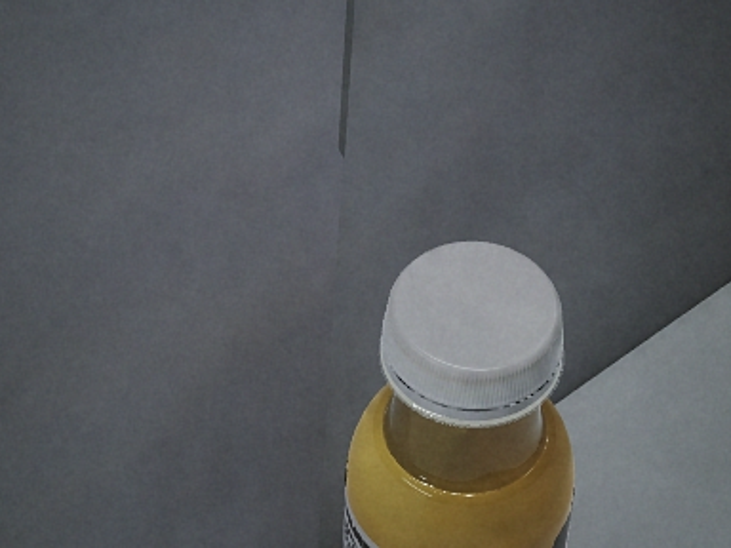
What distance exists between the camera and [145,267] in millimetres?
673

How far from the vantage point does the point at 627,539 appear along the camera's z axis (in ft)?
2.787

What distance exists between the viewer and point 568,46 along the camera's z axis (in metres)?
0.748

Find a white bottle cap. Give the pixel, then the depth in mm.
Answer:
(467,303), 657 mm

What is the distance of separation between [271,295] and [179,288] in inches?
1.42

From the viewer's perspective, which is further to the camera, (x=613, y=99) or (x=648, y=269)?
(x=648, y=269)

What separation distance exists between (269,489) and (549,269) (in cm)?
10.0

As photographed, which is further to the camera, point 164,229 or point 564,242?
point 564,242

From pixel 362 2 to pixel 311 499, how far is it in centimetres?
17.8

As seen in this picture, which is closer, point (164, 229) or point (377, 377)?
point (164, 229)

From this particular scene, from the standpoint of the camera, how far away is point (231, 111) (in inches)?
25.85

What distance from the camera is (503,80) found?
737mm

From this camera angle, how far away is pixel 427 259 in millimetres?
664

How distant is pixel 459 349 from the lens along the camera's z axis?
649mm

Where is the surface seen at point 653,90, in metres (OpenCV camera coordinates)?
(0.075, -0.048, 0.795)

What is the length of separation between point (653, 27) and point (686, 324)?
0.488 ft

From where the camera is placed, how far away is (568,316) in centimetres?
84.7

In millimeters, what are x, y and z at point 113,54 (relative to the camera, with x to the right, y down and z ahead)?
(-51, -44, 614)
